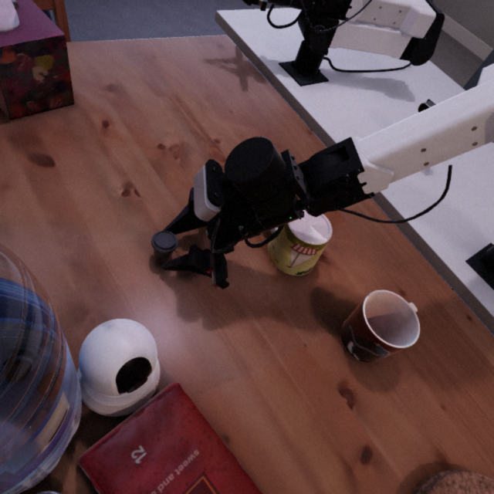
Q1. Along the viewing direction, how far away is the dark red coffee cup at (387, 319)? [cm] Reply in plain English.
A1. Somewhere near 54.8 cm.

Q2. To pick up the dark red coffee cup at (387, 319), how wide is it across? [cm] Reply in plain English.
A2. roughly 10.5 cm

